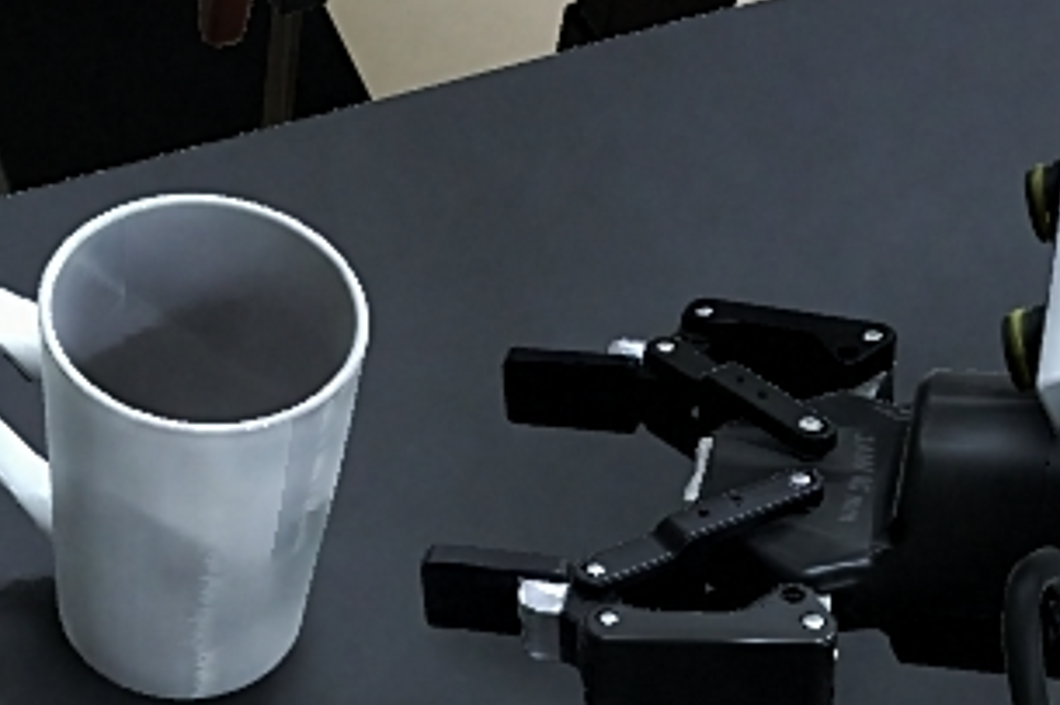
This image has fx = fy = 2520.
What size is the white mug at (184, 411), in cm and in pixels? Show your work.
Actual size: about 12.3 cm
Edge pixels: (76, 232), (302, 607)
Size in the image = sqrt((302 - 76)^2 + (607 - 232)^2) = 438 px
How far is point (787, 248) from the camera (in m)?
0.852
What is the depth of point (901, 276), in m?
0.848
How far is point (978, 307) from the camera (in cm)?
84.2
